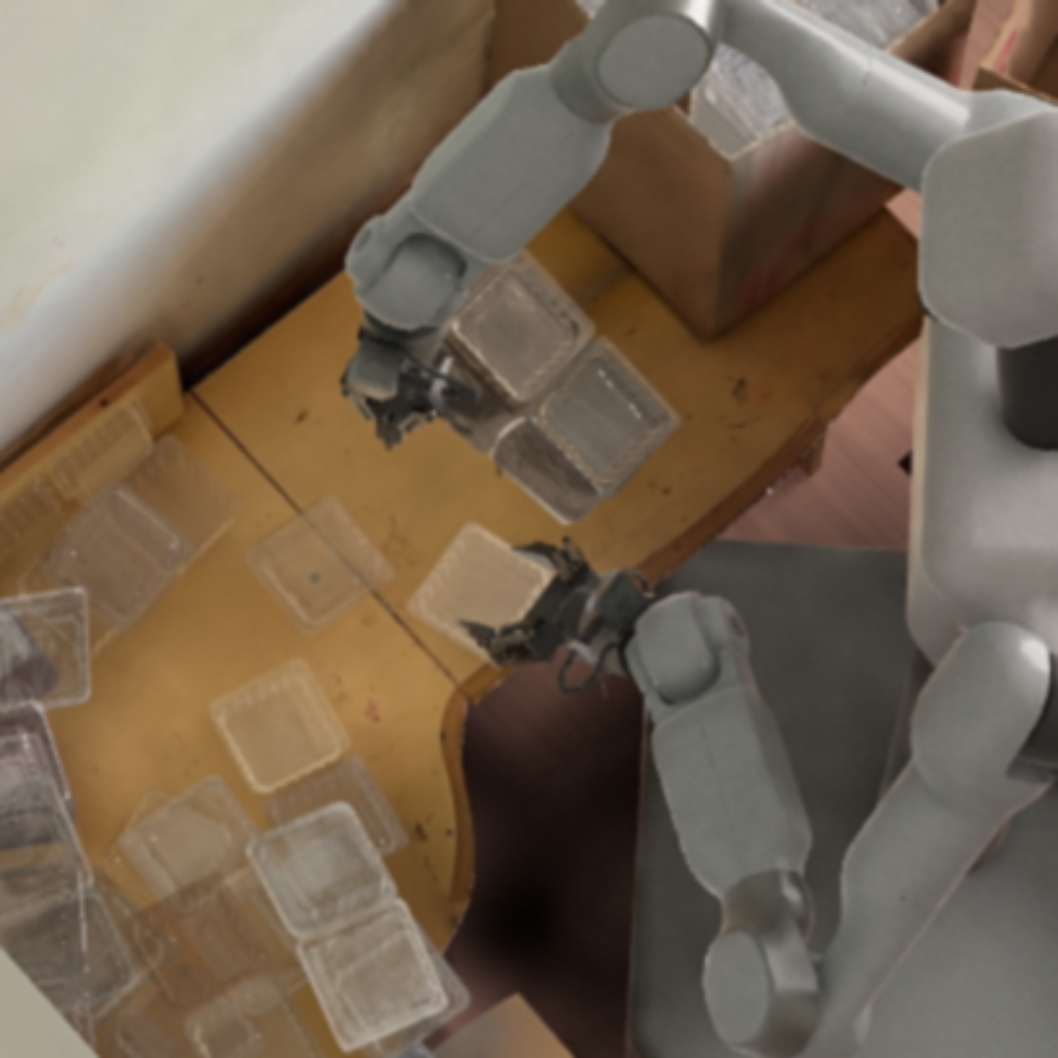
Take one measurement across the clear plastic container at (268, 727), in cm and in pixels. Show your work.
Actual size ≈ 9.1 cm
Edges: (259, 802), (347, 751)
Size in the image = √((347 - 259)² + (802 - 751)²) = 102 px
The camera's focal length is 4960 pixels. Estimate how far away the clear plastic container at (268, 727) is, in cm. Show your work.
Depth = focal length × actual size / size in the image = 4960 × 9.1 / 102 = 442.5 cm
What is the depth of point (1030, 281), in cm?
356.5
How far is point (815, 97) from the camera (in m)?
3.922
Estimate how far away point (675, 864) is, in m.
4.931
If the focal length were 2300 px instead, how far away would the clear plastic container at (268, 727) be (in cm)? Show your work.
Depth = focal length × actual size / size in the image = 2300 × 9.1 / 102 = 205.2 cm
